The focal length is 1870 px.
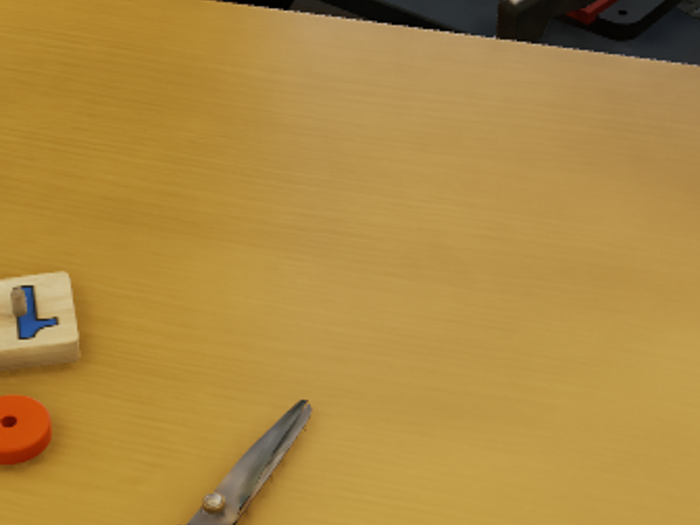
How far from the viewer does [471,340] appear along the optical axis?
88.4 cm

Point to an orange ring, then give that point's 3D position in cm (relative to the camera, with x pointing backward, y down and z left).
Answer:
[7, 438], at (-81.3, 7.8, 15.1)

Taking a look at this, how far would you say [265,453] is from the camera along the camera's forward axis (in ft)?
2.670

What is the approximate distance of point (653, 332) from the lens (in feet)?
2.923

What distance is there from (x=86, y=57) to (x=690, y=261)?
368mm

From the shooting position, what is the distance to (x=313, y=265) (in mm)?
927

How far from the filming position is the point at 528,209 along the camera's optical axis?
3.165ft

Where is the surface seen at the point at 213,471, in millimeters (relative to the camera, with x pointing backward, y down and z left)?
(-813, 92, 60)

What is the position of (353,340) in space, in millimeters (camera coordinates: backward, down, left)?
(-883, 37, -1)

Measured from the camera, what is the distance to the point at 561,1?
1148 millimetres

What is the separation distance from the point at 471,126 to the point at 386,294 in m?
0.151

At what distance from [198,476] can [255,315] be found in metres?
0.111

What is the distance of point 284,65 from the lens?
3.507 feet

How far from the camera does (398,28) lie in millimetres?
1101
